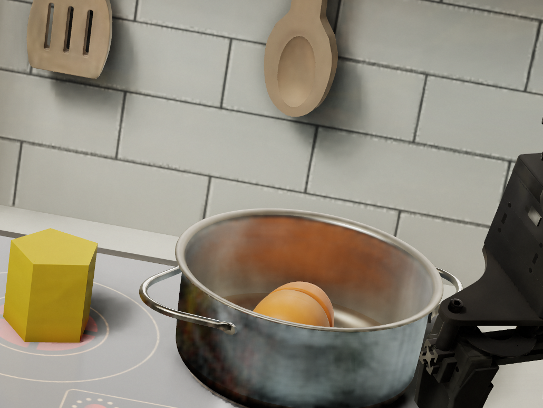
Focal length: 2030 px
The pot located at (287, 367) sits 871 millimetres from the camera.
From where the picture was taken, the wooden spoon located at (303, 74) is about 993 millimetres away.
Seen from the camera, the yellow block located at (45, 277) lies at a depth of 908 millimetres.
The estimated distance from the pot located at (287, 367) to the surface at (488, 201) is 202 millimetres.
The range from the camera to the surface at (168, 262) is 1019 millimetres.
